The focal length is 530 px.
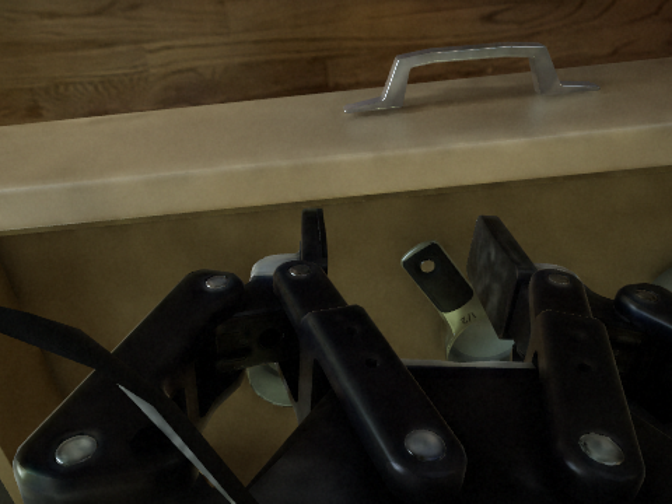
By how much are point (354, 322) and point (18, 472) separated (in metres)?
0.055

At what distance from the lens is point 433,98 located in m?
0.287

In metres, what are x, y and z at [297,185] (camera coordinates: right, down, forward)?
(-0.016, -0.028, 0.222)

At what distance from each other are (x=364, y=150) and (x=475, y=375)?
140 millimetres

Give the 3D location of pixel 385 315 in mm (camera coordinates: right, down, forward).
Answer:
(35, 45, 370)

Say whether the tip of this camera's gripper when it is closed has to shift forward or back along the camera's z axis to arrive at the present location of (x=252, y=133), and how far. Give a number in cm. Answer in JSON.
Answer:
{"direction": "forward", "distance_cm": 8.8}

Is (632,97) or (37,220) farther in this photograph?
(632,97)

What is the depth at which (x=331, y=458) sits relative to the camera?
3.08 inches

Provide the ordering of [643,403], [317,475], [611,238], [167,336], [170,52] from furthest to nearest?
[170,52] > [611,238] > [643,403] > [167,336] > [317,475]

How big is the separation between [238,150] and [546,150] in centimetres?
13.2

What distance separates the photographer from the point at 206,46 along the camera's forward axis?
39.55 inches

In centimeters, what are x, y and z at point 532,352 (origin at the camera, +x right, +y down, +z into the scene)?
(4.0, 2.0, 10.7)

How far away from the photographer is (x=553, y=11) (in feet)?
3.251

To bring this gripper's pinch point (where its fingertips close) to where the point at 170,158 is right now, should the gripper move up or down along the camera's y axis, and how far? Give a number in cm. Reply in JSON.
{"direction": "up", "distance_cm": 3.6}

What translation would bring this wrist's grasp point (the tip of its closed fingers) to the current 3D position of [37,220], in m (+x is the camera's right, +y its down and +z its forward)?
(-0.148, -0.008, 0.056)

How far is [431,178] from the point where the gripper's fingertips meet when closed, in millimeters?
60

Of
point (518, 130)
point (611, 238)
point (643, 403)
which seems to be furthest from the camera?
point (611, 238)

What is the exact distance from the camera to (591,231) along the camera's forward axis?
34.2 cm

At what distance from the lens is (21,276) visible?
348 millimetres

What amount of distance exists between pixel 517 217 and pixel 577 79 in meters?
0.088

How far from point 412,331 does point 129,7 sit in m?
0.892

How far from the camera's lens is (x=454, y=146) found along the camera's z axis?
21.6 cm

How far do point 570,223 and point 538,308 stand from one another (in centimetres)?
25.1

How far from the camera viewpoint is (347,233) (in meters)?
0.338

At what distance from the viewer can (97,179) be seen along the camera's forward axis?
8.67 inches

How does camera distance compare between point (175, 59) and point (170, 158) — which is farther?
point (175, 59)

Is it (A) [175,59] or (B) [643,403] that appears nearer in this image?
(B) [643,403]
